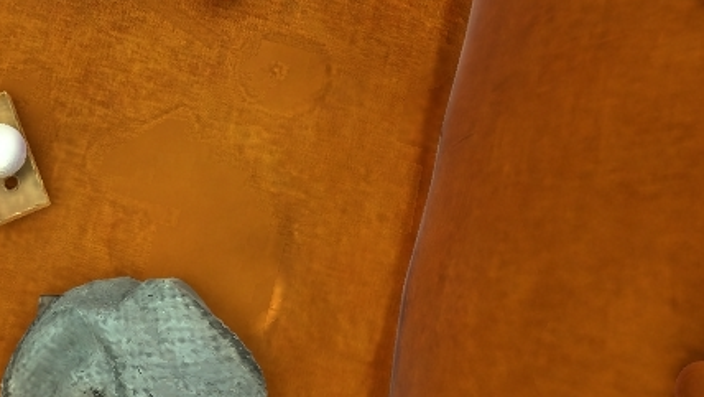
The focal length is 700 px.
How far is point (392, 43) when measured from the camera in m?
0.529

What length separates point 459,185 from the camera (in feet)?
1.390

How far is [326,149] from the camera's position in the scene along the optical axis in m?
0.501

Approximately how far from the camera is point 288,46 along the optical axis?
1.672ft

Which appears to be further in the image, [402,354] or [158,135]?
[158,135]

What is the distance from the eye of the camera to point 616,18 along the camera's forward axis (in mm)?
350

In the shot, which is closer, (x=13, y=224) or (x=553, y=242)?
(x=553, y=242)

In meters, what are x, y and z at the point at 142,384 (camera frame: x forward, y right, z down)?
(0.377, -0.116, 0.102)

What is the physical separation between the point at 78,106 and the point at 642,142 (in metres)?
0.356

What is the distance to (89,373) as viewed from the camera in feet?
1.239

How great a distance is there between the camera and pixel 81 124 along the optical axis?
472 millimetres

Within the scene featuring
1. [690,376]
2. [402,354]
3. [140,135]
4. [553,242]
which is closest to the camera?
[690,376]

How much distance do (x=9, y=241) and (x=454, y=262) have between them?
0.291m

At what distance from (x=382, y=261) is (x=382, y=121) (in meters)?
0.102

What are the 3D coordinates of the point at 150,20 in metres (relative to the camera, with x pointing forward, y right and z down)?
(0.495, -0.149, -0.132)

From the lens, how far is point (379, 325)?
0.487m

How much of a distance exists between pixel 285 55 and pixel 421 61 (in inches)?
4.09

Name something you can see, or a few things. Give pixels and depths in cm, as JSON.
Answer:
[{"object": "grey cloth", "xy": [189, 378], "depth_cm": 38.8}]
